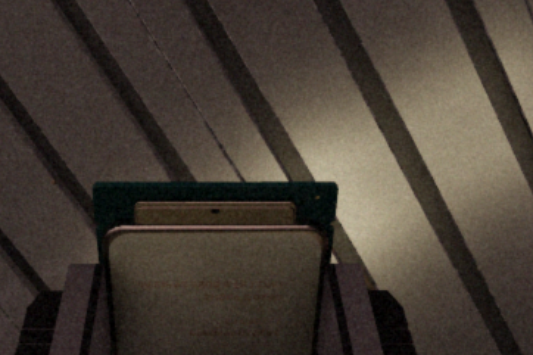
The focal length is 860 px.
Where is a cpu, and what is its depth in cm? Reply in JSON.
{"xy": [178, 311], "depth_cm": 17.0}
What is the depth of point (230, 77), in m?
0.32
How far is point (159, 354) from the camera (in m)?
0.18
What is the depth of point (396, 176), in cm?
33.6
